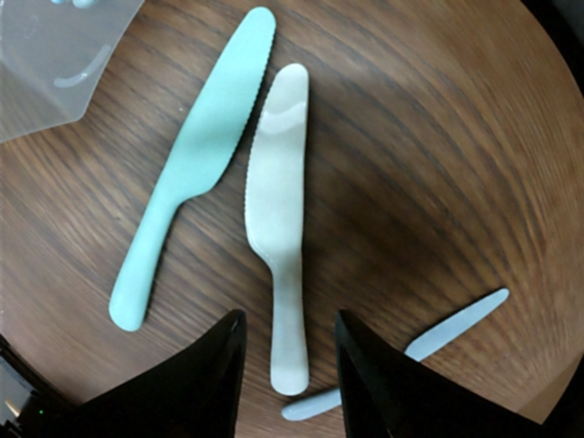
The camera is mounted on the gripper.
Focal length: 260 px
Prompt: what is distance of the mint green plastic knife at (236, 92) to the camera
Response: ~81 mm

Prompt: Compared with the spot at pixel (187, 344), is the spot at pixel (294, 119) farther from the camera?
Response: no

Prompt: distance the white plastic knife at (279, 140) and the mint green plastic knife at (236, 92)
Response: ~23 mm

